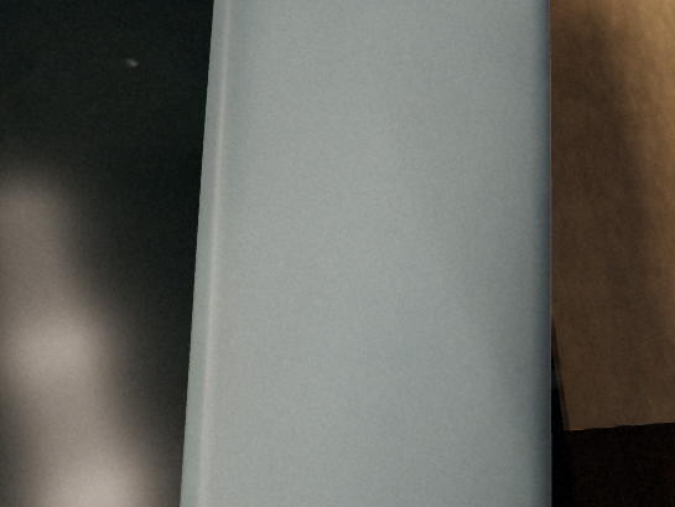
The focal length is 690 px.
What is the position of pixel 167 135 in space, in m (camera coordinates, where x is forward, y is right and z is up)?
(0.249, -0.061, 0.042)

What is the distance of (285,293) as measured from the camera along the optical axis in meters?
0.07

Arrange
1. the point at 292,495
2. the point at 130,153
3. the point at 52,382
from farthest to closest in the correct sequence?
1. the point at 130,153
2. the point at 52,382
3. the point at 292,495

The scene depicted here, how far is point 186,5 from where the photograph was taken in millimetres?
262

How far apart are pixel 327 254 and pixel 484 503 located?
27mm

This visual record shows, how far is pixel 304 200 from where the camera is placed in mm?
66

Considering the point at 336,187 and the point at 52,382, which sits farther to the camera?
the point at 52,382

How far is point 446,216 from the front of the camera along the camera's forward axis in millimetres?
65

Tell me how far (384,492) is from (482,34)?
0.145ft

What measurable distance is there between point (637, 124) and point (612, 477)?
0.304 feet

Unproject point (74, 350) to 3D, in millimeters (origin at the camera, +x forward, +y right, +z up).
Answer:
(229, -86, -32)

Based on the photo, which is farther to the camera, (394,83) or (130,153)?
(130,153)

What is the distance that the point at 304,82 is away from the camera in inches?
2.63

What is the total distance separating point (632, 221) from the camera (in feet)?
0.47

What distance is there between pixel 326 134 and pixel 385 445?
1.17 inches

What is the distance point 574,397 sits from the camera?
0.445ft

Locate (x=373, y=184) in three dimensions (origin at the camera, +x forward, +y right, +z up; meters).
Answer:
(0.066, 0.003, 0.007)

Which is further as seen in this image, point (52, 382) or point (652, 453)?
point (52, 382)

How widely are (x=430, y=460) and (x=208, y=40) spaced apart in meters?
0.23

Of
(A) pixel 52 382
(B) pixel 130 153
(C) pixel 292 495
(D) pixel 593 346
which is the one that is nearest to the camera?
(C) pixel 292 495

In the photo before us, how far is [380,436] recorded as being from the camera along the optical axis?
6.3 centimetres

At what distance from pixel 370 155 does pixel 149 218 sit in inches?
7.39

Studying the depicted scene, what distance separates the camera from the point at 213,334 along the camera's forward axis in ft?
0.21
